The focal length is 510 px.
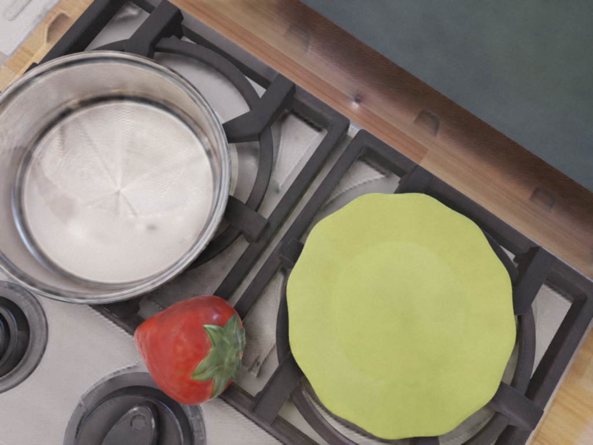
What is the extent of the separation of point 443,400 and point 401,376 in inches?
0.77

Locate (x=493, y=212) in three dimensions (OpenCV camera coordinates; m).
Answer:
(0.100, -0.005, 0.261)

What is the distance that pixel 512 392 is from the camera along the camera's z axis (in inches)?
8.42

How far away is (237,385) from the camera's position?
0.224m

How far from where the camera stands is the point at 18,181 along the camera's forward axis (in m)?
0.215

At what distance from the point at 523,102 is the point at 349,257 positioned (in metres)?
0.088

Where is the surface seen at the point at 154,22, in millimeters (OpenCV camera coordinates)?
(-65, -91, 235)

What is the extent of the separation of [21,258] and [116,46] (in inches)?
4.16

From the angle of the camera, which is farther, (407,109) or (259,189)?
(407,109)

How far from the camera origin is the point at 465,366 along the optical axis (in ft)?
0.697

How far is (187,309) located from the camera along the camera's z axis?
0.616 feet

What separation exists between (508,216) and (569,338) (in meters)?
0.065

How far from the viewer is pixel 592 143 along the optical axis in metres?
0.185

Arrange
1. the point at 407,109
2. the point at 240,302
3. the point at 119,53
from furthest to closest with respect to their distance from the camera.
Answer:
the point at 407,109 > the point at 240,302 > the point at 119,53

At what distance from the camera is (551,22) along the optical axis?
146mm

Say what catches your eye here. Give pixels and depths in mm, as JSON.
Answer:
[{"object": "yellow-green plate", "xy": [439, 305], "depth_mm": 215}, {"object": "red strawberry", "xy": [180, 357], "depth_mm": 180}]

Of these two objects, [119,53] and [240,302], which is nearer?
[119,53]

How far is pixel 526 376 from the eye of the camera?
220 mm
